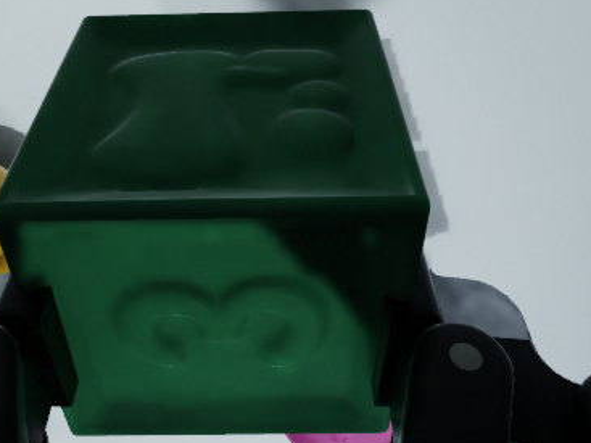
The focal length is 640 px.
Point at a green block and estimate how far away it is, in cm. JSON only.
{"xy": [281, 132], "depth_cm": 9.3}
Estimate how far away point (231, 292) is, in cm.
9.0
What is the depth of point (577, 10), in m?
0.255
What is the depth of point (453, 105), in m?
0.280
